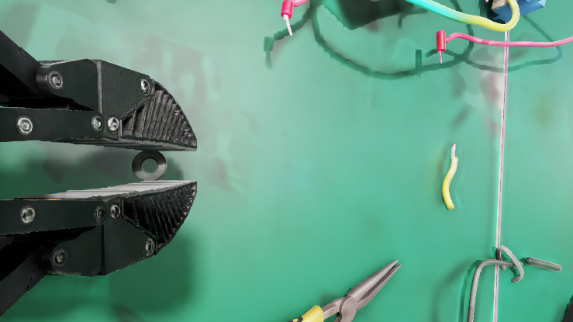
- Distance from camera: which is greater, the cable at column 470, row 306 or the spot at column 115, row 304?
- The cable at column 470, row 306
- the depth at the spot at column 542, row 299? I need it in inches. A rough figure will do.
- 15 in
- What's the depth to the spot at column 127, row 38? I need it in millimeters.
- 268 mm
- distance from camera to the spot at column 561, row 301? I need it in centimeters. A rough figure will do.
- 40 cm
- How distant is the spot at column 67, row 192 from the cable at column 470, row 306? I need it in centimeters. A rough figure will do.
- 35 cm
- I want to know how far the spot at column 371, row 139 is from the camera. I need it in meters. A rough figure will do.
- 0.32 m
